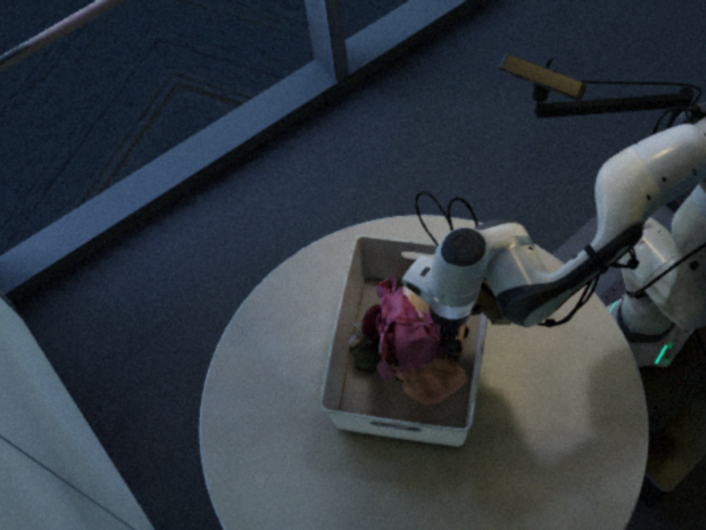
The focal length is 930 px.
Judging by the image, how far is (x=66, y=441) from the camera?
7.902 ft

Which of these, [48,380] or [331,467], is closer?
[331,467]

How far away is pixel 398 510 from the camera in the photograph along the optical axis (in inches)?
70.91

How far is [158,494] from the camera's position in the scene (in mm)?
2954

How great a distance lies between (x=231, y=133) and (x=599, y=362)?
197.5 centimetres

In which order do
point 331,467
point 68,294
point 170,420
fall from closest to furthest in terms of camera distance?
point 331,467 → point 170,420 → point 68,294

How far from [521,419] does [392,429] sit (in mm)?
271

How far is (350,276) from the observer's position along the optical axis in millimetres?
1879

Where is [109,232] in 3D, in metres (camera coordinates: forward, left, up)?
(3.349, 0.878, 0.117)

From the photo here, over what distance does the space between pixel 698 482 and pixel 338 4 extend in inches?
77.51

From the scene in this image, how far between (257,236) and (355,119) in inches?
24.06

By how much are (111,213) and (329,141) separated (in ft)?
2.781

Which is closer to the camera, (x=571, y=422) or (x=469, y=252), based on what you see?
(x=469, y=252)

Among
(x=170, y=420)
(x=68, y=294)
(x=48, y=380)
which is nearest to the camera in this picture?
(x=48, y=380)

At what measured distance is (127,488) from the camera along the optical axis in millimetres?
2947

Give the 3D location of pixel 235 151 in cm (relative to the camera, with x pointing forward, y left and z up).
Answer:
(346.5, 44.0, 42.3)

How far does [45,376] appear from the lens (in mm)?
2850

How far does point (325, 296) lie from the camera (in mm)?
2019

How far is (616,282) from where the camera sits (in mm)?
2192

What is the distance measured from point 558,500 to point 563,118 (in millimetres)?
2022

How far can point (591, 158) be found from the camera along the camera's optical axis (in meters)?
3.405

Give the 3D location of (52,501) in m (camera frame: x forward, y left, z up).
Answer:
(1.771, 0.573, -0.450)

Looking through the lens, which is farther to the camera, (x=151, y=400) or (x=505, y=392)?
(x=151, y=400)
